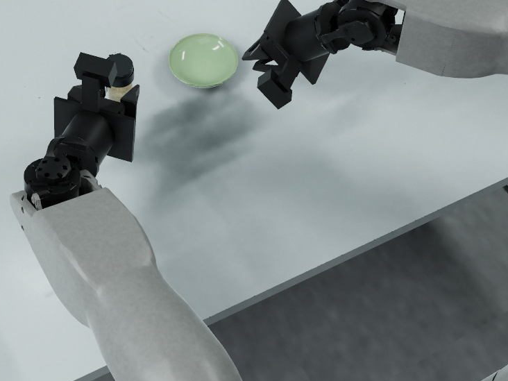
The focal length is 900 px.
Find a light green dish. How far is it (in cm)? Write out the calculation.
Location: (203, 57)
Edge pixels: (168, 60), (237, 60)
Span in pixels = 237 - 168 = 69 px
Physical span ≈ 10.0 cm
Distance from the camera = focal length * physical span / span in pixels = 900 * 10.0 / 69 = 130.4 cm
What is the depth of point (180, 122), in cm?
126.1
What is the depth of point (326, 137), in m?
1.257
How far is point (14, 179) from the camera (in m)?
1.201
